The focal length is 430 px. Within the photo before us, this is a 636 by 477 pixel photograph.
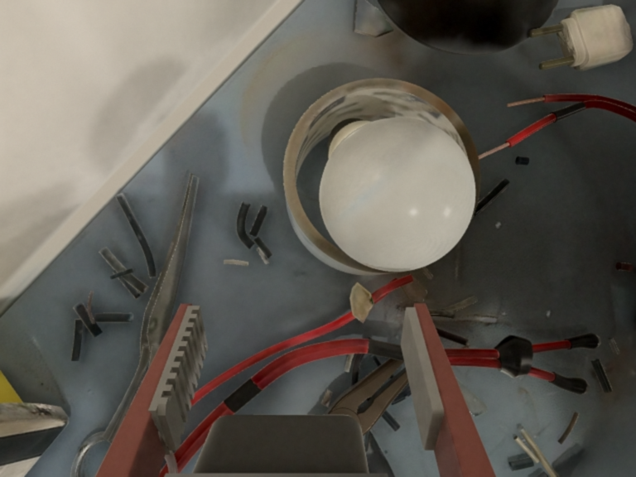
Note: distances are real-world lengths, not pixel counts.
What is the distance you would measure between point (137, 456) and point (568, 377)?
0.685ft

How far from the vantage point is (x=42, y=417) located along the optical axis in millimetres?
187

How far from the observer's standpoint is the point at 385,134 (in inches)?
5.69

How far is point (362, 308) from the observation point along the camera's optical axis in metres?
0.211

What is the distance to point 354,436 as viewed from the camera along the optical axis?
0.063 metres

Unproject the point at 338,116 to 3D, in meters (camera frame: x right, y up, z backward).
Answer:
(0.010, 0.059, -0.208)

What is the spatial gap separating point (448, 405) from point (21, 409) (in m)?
0.175

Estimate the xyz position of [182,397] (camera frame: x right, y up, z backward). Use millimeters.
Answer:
(-40, -47, -125)

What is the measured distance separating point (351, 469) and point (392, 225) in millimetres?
94

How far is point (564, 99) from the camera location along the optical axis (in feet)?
0.765

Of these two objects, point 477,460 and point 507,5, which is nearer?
point 477,460

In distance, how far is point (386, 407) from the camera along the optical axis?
0.206m

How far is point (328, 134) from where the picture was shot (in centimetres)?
22.8

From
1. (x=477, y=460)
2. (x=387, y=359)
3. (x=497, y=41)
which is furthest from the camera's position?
(x=497, y=41)

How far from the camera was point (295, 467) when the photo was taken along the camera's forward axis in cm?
5.5

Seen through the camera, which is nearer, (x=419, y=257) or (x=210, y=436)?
(x=210, y=436)
